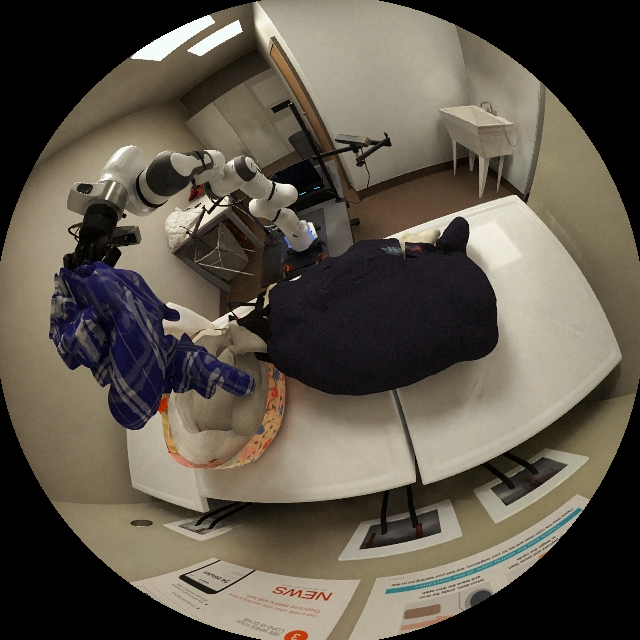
Q: Distance of the dark navy clothing at pixel (359, 293) from the lens? Measure in mm. Just the number.
A: 394
Q: delta depth the surface at (239, 177) vs the blue checkered shirt at pixel (98, 316)? Measure in mm. Just the number.
A: 435
Q: Distance between the blue checkered shirt at pixel (98, 316) and the dark navy clothing at pixel (359, 293) please
Measure in mm. Just the number.
A: 410
Q: Is the camera closer to the surface at (341, 244) than to the surface at (380, 330)?
A: nope
Q: which one closer to camera, the surface at (300, 569) or the surface at (220, 545)?
A: surface at (300, 569)
Q: Depth reading at the surface at (416, 287)? Measure in mm. Just the number.
A: 363
